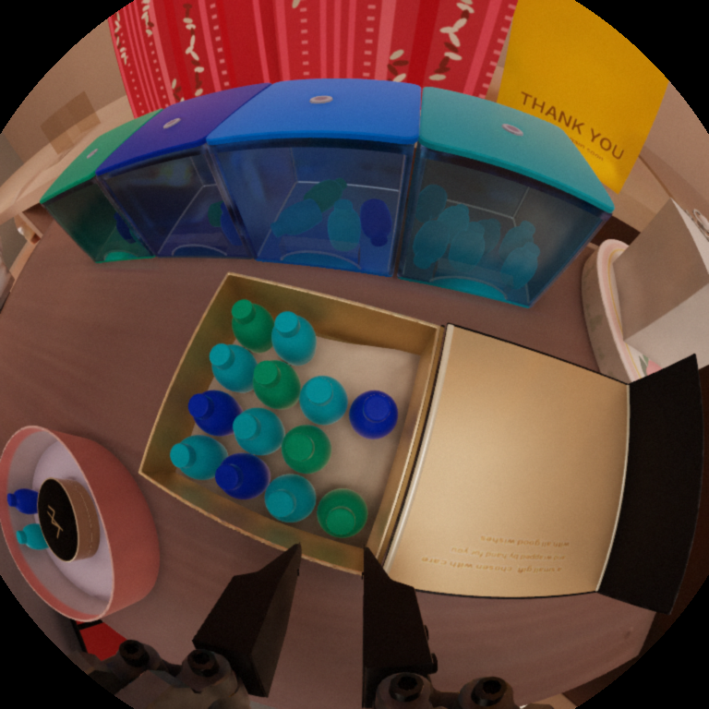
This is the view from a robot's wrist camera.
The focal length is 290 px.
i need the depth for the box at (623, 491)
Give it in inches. 3.9 inches.
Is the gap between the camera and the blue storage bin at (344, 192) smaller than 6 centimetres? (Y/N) N.
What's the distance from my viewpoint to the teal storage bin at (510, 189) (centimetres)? 12.0 centimetres.
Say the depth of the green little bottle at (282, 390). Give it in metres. 0.147 metres.
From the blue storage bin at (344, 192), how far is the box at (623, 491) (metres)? 0.240 metres.
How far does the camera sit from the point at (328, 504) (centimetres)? 12.6 centimetres.
